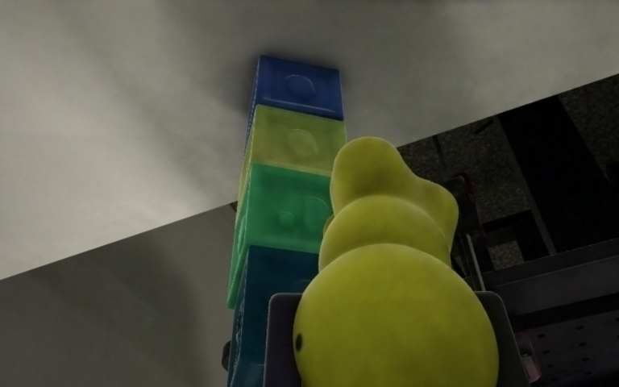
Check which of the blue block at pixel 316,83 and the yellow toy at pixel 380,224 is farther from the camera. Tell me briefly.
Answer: The farther one is the blue block.
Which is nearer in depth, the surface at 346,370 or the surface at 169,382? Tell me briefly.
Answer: That would be the surface at 346,370.
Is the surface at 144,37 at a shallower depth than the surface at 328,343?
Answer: No.
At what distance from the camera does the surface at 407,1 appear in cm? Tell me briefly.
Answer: Somewhere near 31.9 centimeters.
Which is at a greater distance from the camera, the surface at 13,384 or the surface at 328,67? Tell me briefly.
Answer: The more distant is the surface at 13,384.
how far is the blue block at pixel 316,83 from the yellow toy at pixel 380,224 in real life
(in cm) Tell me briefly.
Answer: About 24.5 centimeters, straight-line.
